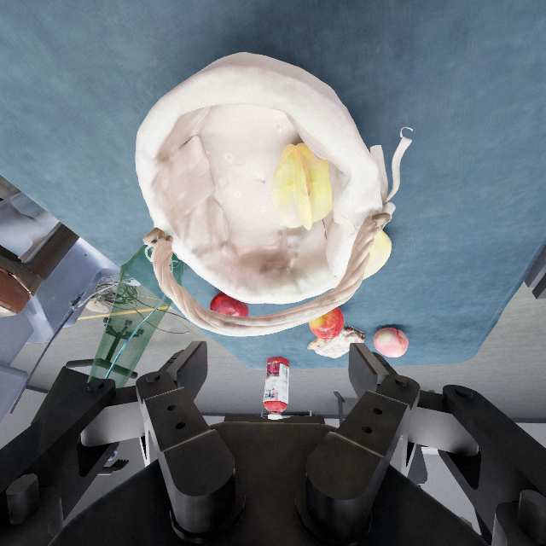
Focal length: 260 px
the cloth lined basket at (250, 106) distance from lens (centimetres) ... 24
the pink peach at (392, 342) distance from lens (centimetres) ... 58
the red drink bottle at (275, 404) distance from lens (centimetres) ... 75
